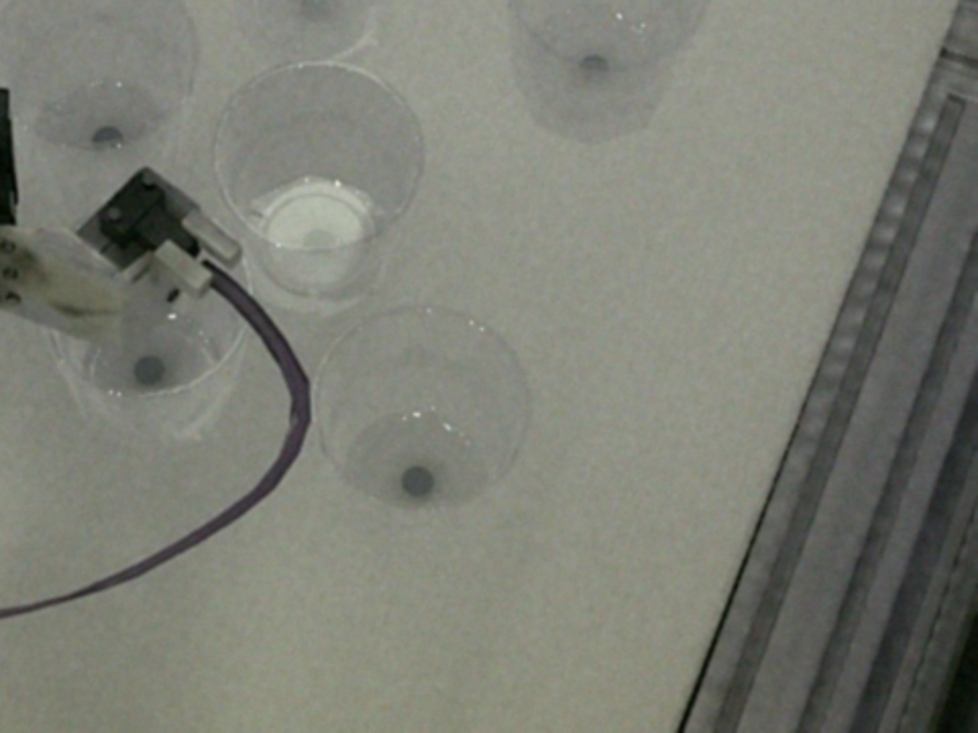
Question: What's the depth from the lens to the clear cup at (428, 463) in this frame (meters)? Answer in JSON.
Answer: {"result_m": 1.45}

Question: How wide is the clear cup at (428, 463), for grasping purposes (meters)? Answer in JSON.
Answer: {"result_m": 0.08}

